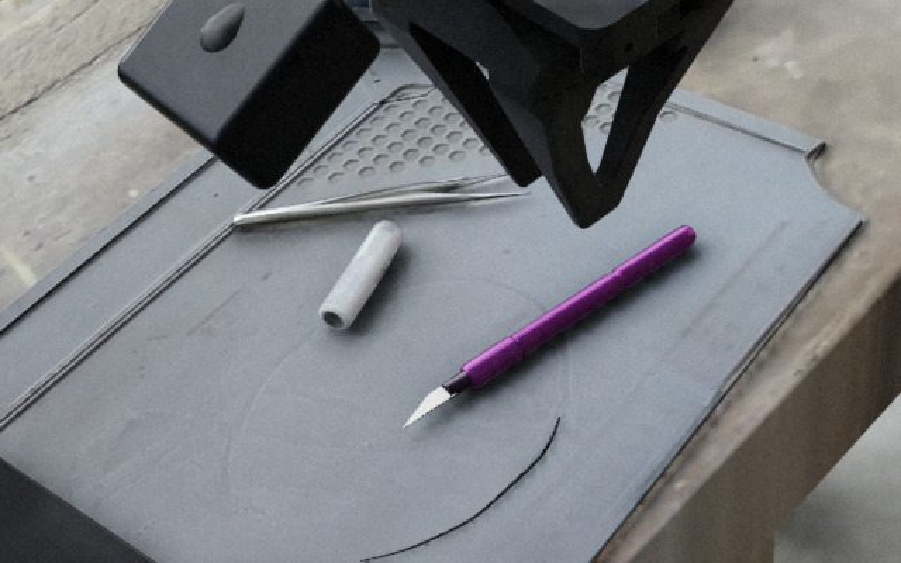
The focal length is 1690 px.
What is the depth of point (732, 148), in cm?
59.1
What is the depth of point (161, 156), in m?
0.63
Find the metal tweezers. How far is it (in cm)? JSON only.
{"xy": [411, 200], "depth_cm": 58.6}
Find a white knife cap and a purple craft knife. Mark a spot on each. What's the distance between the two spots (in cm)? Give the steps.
White knife cap: at (344, 299), depth ≈ 54.6 cm
Purple craft knife: at (580, 303), depth ≈ 53.6 cm
Offset in the image plane ≈ 7.6 cm
Depth offset = 54.6 − 53.6 = 1.0 cm
Total distance = √(offset in the image plane² + depth offset²) = √(7.6² + 1.0²) = 7.7 cm
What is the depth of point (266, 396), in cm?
53.4
